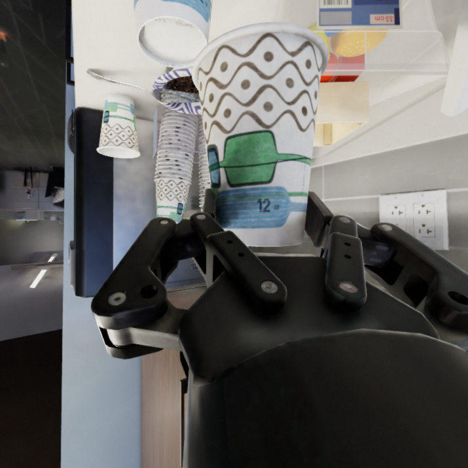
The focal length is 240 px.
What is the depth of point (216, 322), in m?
0.073
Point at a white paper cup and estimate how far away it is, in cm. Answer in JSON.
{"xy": [113, 144], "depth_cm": 48.1}
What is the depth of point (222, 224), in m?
0.150
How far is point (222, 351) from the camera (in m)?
0.065
